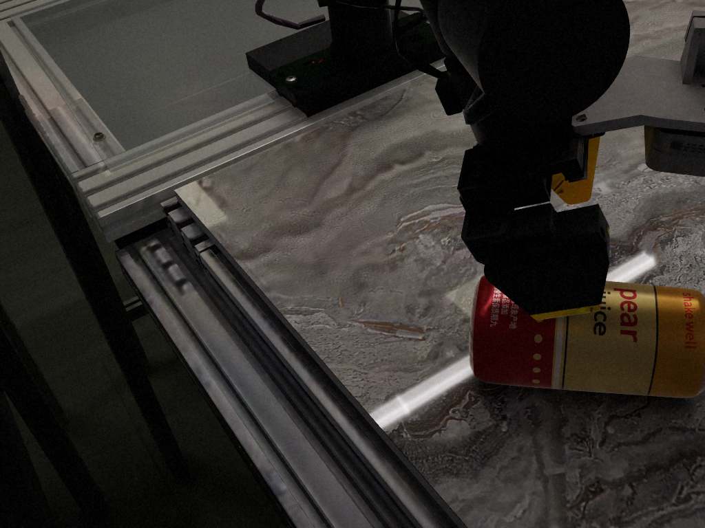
Depth check: is the spot at pixel (x=416, y=185) in front of the spot at pixel (x=144, y=500) from the camera's point of view? Yes.
Depth check: is the spot at pixel (x=359, y=205) in front of the spot at pixel (x=565, y=283) from the camera's point of view? No.
Depth check: is the spot at pixel (x=348, y=68) in front of the spot at pixel (x=39, y=421) from the camera's point of view? Yes.
Find the depth of the spot at pixel (x=235, y=526). I need it in centimeters. Tell me briefly. Looks like 132.3 centimetres.
How far is the spot at pixel (x=348, y=68) located from the spot at pixel (x=565, y=283), in centimeters? Tell me briefly. Straight line: 48.6 centimetres.
